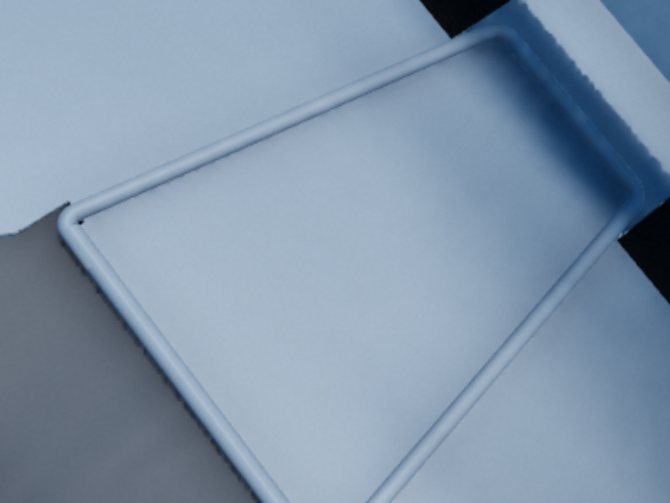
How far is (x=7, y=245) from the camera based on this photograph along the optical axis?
17.9cm

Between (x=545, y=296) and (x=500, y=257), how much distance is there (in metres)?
0.012

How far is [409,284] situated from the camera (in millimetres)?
195

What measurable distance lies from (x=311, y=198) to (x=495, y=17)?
0.060 meters

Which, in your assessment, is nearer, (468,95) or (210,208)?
(210,208)

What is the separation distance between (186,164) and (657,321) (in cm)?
9.9

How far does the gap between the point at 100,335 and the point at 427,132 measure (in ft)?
0.254

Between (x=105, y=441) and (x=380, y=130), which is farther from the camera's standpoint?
(x=380, y=130)

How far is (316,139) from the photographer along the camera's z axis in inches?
7.86

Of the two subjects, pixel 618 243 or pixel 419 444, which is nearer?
pixel 419 444

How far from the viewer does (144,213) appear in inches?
7.33

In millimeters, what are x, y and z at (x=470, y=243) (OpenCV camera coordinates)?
(27, -1, 201)

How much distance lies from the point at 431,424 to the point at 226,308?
0.143ft

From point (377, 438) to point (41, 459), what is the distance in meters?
0.060

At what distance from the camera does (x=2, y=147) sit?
18.4cm

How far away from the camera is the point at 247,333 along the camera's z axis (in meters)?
0.184

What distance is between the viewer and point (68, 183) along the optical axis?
18.4 cm

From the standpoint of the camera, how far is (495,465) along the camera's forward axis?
0.614ft

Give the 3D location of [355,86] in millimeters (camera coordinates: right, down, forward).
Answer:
(4, -33, 202)

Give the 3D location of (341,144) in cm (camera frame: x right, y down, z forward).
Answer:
(0.1, -2.1, 20.1)

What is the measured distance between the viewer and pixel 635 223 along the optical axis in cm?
21.1
